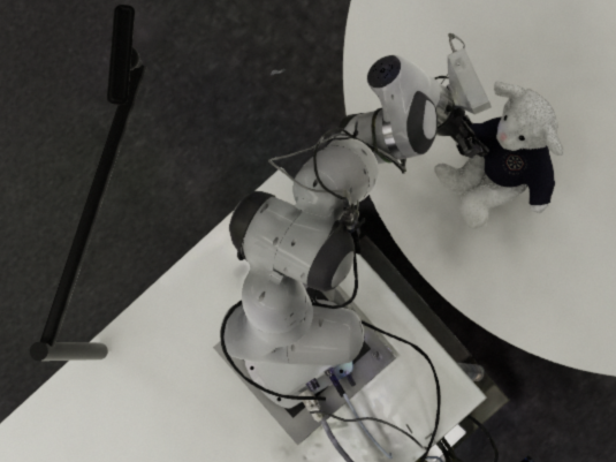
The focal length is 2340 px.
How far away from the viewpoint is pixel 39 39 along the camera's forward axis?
5.43 metres

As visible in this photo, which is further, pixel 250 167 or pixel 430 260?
pixel 250 167

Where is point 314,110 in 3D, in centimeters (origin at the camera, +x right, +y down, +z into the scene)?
(1.6, -27.5, 532.1)

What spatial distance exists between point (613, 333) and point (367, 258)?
86.4 cm

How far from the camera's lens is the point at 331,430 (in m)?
4.47

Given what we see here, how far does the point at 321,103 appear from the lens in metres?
5.32

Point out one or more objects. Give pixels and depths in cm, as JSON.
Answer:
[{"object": "white stuffed toy", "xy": [515, 163], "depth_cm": 439.3}]

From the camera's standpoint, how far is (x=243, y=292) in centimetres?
391.8

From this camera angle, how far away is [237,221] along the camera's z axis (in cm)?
387.8

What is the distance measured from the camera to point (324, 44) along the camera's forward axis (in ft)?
17.47

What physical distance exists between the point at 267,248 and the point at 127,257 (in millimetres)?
1554

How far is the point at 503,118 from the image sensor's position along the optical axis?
170.30 inches

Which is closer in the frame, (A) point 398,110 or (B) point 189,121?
(A) point 398,110

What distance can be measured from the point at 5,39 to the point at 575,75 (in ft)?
5.08

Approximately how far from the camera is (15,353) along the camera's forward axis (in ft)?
17.73

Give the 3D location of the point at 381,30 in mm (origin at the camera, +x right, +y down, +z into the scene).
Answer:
(144, -391, 4567)

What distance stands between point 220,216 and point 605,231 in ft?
3.80

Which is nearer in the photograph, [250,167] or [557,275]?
[557,275]
